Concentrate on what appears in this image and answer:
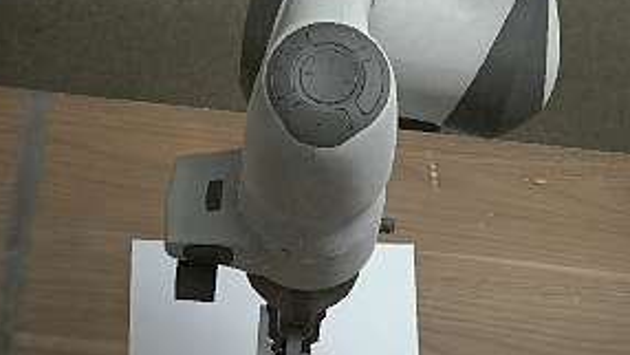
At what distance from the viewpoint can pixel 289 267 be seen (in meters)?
1.263

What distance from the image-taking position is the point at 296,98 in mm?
1150

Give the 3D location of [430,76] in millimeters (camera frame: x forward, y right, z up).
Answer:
(1223, 67, 59)

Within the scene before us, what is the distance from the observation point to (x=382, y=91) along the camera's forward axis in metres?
1.159

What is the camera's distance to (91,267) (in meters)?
1.613

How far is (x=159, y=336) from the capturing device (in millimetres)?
1587

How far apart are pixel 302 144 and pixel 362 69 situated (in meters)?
0.053

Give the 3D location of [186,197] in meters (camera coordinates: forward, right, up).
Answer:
(1.283, -0.078, -0.012)

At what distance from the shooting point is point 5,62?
272.5 centimetres

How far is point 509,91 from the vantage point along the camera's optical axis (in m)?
1.219

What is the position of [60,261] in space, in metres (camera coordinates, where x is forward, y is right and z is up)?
(1.613, -0.195, -0.064)

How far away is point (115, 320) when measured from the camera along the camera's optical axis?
159.2 cm

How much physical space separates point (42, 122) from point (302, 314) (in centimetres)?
42.3

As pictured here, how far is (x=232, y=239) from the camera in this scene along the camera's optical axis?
1262mm
